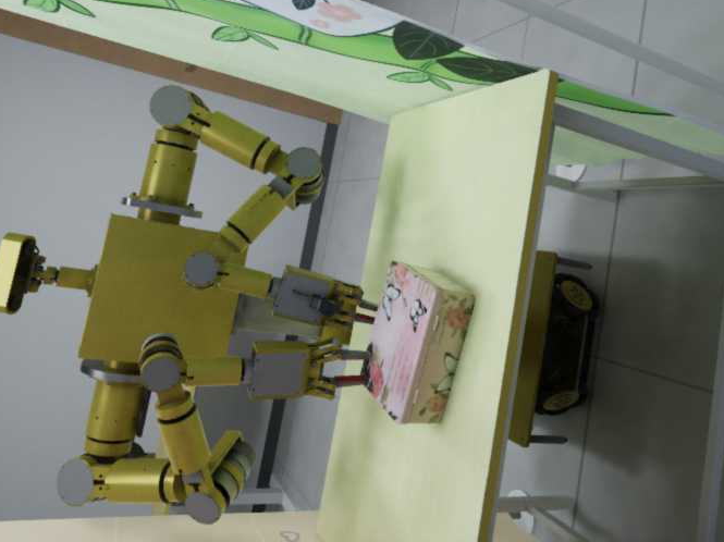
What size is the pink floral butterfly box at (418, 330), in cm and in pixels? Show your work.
Actual size ≈ 26.9 cm
Endpoints: (394, 421), (435, 271)
Size in the image = √((435 - 394)² + (421 - 271)²) = 156 px
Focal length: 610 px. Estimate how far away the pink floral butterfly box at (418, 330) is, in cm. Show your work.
Depth = focal length · actual size / size in the image = 610 · 26.9 / 156 = 105.2 cm
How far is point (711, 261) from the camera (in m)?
1.494
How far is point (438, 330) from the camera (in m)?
1.023
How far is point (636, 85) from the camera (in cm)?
183.2
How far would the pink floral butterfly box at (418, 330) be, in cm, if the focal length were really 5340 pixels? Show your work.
Depth = focal length · actual size / size in the image = 5340 · 26.9 / 156 = 920.8 cm
